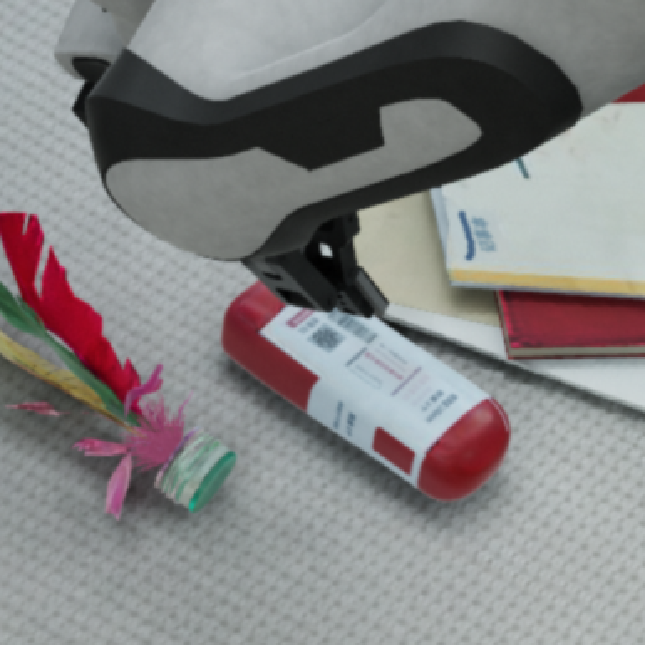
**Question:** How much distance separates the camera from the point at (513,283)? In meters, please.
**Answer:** About 1.58 m

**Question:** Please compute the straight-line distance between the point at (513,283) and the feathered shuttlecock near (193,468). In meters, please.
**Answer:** About 0.22 m

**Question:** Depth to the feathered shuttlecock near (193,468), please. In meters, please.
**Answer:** About 1.47 m

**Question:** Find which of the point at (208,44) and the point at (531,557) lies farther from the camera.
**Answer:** The point at (531,557)

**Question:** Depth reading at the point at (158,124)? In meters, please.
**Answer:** About 1.10 m

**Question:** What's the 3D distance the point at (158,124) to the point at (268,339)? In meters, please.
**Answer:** About 0.43 m

